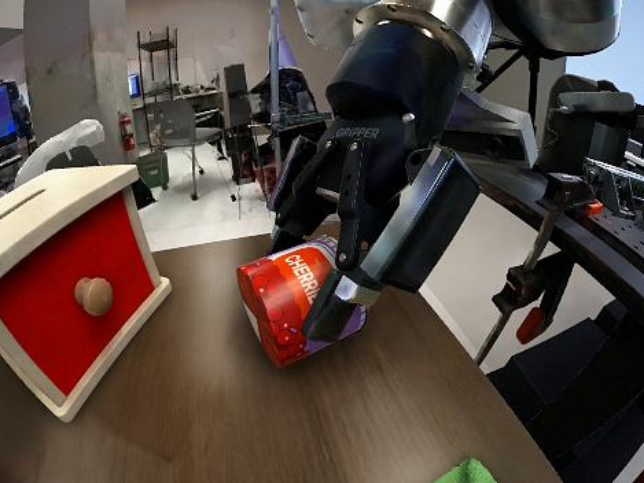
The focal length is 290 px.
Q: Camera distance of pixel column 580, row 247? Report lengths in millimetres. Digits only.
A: 173
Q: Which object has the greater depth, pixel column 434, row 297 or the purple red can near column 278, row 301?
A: pixel column 434, row 297
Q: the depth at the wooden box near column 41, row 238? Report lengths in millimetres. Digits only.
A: 100
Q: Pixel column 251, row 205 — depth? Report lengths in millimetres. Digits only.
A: 2062
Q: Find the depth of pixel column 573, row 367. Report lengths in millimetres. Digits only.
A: 563
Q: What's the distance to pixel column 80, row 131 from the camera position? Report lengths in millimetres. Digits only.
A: 1029
